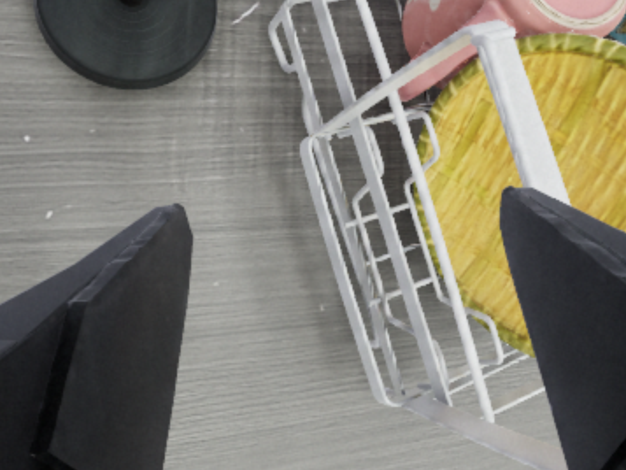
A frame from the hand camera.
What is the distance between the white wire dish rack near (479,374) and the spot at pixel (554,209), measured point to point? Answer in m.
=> 0.221
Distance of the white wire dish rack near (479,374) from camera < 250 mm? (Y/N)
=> N
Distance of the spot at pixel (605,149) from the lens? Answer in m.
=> 0.339
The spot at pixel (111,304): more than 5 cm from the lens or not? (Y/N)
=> Y
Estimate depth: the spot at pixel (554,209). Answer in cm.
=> 12.3
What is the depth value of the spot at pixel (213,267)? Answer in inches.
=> 17.2
